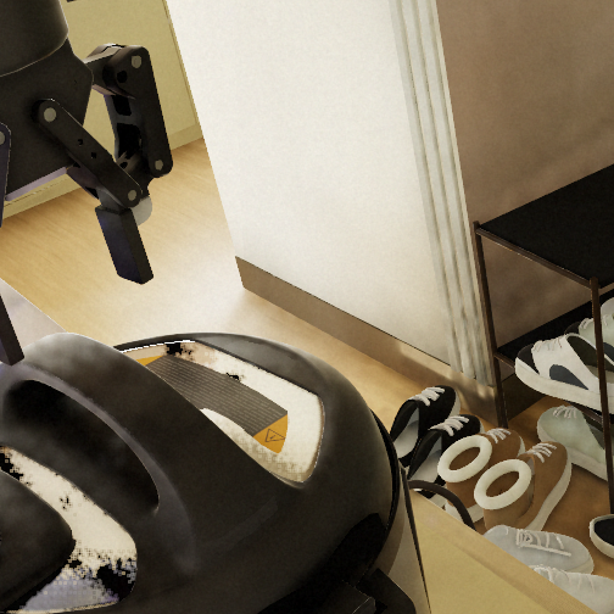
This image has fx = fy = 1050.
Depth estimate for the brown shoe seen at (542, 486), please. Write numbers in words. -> Six feet.
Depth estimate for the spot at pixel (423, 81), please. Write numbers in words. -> Six feet.
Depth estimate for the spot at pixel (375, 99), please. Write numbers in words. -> Seven feet.
